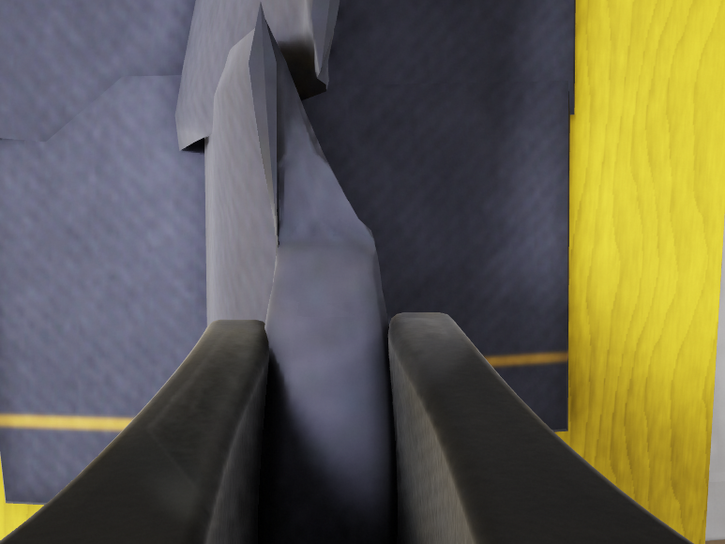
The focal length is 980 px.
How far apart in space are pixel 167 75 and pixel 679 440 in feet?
0.45

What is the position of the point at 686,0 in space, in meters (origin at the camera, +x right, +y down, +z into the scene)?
(0.067, -0.056, 0.207)

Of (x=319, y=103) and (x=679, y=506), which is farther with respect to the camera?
(x=679, y=506)

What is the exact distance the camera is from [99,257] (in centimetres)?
17.5

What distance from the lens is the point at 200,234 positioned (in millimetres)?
172

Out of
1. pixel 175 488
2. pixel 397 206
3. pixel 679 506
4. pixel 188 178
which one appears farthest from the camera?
pixel 679 506

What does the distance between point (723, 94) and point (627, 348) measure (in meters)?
0.06

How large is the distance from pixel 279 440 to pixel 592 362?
0.14 metres

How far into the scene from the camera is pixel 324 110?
0.629 feet

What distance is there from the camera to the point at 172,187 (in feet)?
0.56

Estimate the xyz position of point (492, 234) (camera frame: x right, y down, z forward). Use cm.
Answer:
(2.7, -0.8, 20.1)

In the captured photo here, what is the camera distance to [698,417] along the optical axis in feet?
0.72

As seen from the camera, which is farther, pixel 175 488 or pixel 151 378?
pixel 151 378

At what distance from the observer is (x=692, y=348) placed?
0.715 ft

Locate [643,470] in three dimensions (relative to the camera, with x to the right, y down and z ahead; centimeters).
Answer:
(6.2, 4.4, 22.0)

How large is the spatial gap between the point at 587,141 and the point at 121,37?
9.7 cm

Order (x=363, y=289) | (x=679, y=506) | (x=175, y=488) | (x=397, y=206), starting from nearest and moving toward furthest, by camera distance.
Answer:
(x=175, y=488)
(x=363, y=289)
(x=397, y=206)
(x=679, y=506)

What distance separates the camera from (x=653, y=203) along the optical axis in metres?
0.21

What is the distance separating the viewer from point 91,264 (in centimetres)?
17.5

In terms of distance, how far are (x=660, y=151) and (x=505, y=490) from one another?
0.16 m

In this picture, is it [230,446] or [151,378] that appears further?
[151,378]

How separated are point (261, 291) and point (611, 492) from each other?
0.235 ft

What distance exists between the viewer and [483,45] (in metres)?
0.20
